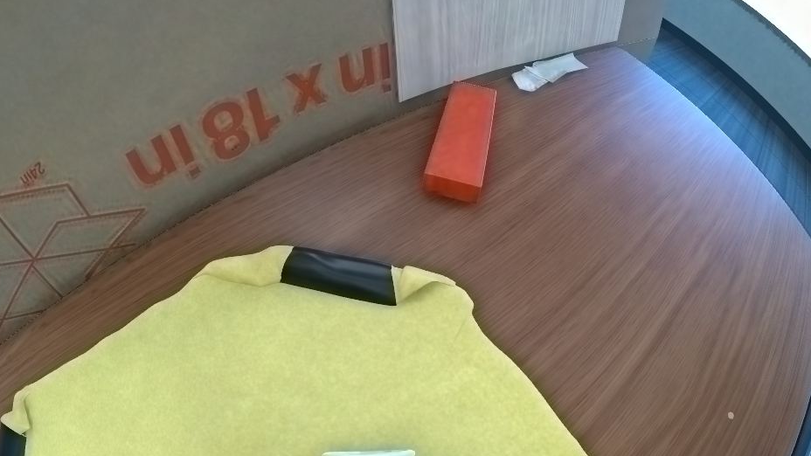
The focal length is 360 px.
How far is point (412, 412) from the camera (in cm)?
12.3
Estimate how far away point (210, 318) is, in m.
0.142
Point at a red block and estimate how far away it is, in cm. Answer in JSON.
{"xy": [461, 155], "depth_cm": 17.3}
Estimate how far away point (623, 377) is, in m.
0.126
